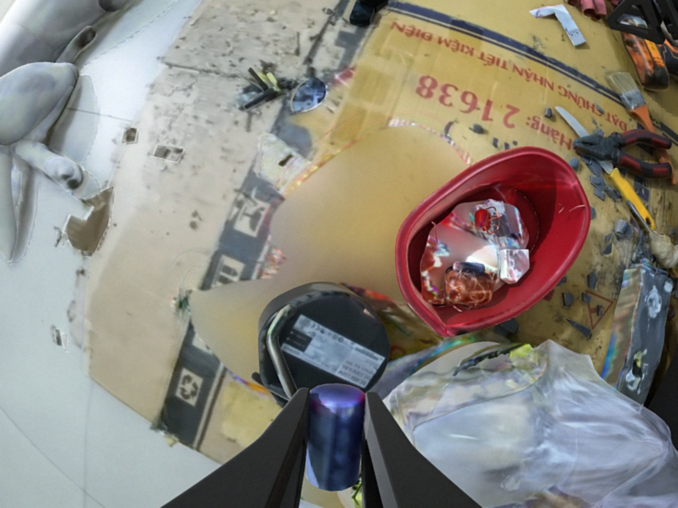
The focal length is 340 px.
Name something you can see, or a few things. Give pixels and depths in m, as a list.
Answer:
- grey rectangular box (642, 325): 0.280 m
- yellow handled knife (614, 176): 0.329 m
- capacitor (326, 432): 0.092 m

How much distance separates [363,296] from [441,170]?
161 mm

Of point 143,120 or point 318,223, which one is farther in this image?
point 143,120

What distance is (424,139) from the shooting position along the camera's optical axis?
36.4cm

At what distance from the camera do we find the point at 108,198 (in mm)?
402

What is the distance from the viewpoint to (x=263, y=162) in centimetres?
37.8

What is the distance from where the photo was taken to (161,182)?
399 mm

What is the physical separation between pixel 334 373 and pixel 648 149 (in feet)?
1.705

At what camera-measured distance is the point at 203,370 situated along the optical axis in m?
0.361

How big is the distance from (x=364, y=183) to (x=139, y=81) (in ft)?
1.316

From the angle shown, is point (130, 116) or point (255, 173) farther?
point (130, 116)

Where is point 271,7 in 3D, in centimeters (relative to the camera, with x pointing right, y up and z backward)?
(-10.1, 36.8, -41.5)

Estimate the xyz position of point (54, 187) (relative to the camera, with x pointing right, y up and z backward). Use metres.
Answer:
(-0.474, 0.111, -0.428)

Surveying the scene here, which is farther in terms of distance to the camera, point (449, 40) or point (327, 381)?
point (449, 40)

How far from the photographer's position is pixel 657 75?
0.300 metres

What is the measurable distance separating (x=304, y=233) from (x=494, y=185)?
0.215m

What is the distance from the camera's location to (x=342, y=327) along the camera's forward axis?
0.288 m

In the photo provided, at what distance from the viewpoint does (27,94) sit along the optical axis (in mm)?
343
